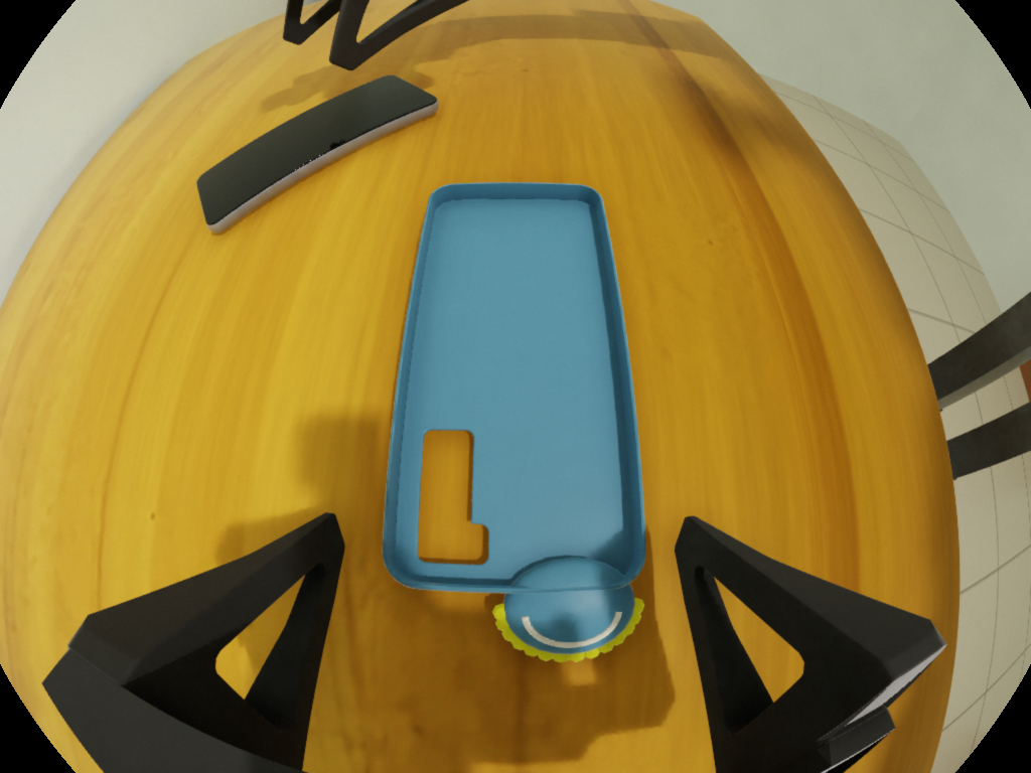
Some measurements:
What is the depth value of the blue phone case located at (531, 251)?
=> roughly 16.3 centimetres
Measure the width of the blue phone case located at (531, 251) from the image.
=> roughly 8.1 centimetres
